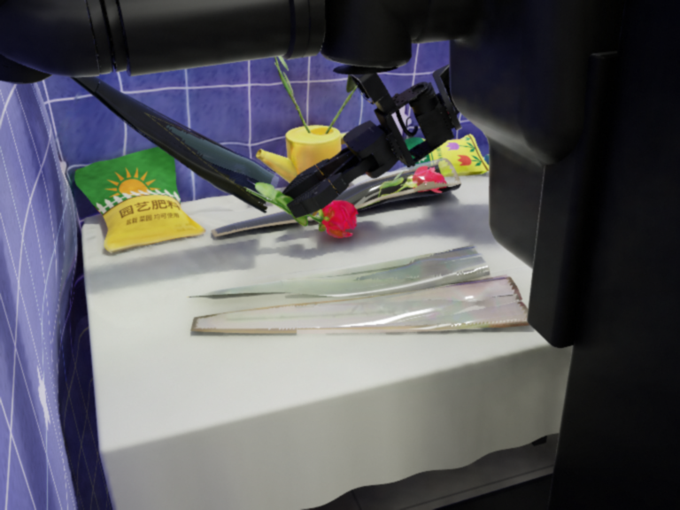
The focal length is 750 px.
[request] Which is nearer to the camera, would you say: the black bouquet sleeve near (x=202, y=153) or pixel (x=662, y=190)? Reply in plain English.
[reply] Pixel (x=662, y=190) is the nearer one.
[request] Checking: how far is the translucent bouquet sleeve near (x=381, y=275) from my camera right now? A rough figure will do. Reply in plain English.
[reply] It's 42in away.
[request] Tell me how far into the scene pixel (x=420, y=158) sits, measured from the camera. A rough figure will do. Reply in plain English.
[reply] 46in.
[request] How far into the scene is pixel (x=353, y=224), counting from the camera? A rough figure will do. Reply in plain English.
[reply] The camera is 47in from pixel (x=353, y=224).
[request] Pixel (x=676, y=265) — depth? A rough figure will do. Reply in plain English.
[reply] Around 23in.
